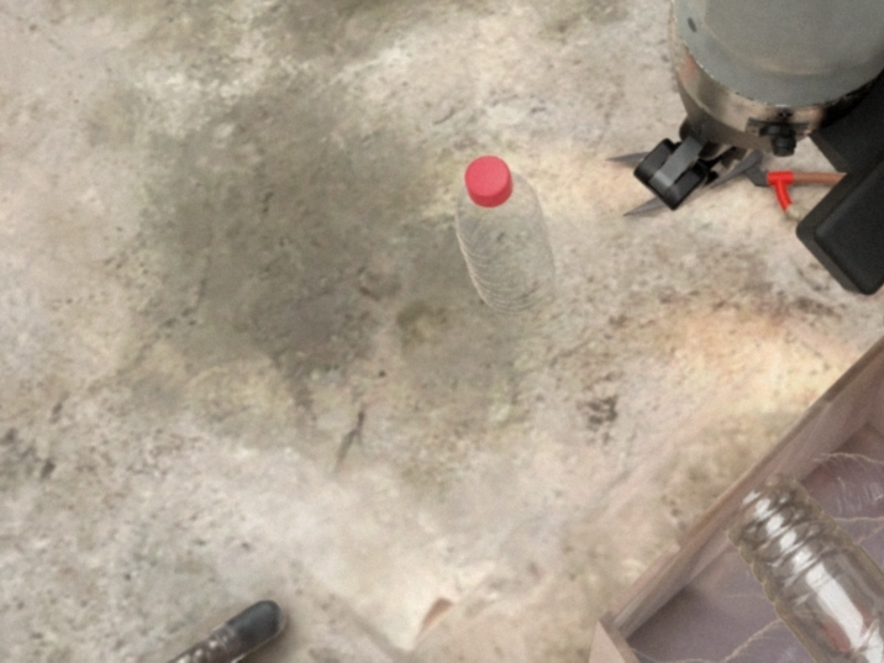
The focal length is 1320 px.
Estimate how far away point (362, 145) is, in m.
1.10
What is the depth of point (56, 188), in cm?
112.9
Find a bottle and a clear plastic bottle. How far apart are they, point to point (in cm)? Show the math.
Bottle: pixel (879, 498), depth ≈ 86.7 cm
Clear plastic bottle: pixel (801, 552), depth ≈ 76.9 cm
Difference in the image plane ≈ 7.9 cm
Depth difference = 86.7 − 76.9 = 9.8 cm
Straight-line distance = √(difference in the image plane² + depth difference²) = √(7.9² + 9.8²) = 12.6 cm
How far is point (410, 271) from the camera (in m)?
1.04
